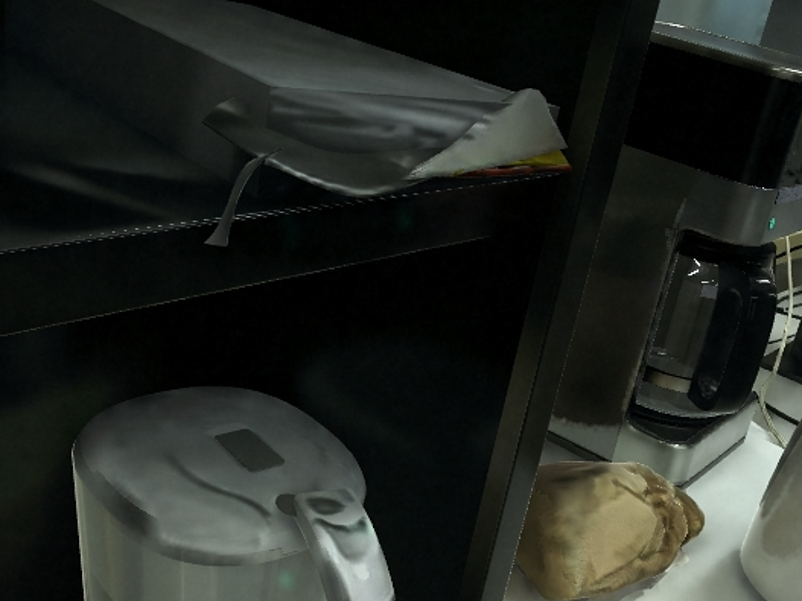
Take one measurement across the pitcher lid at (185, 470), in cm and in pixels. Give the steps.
True size ≈ 15.0 cm
Opposite edges: (76, 470), (362, 470)
Size in the image = 362 - 76 = 286 px
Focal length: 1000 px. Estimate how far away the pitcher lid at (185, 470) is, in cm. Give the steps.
Depth = focal length · true size / size in the image = 1000 · 15.0 / 286 = 52.4 cm
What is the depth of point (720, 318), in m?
0.85
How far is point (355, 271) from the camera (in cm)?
59.3
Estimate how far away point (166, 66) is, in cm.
38.2
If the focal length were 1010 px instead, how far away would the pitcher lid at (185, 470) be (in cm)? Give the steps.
Depth = focal length · true size / size in the image = 1010 · 15.0 / 286 = 53.0 cm
